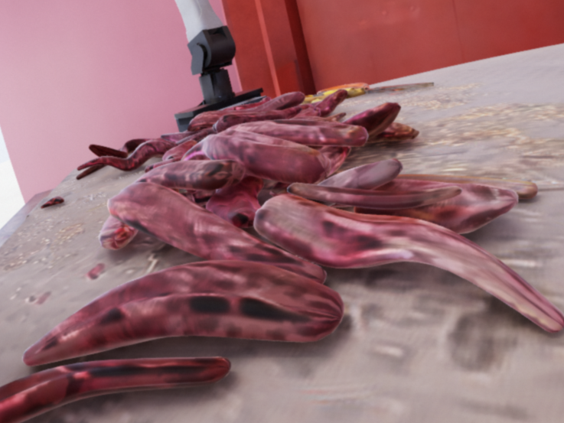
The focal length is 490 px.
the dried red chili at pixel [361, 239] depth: 18cm.
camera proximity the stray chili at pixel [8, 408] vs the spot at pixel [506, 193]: The stray chili at pixel [8, 408].
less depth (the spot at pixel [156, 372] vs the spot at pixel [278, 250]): The spot at pixel [156, 372].
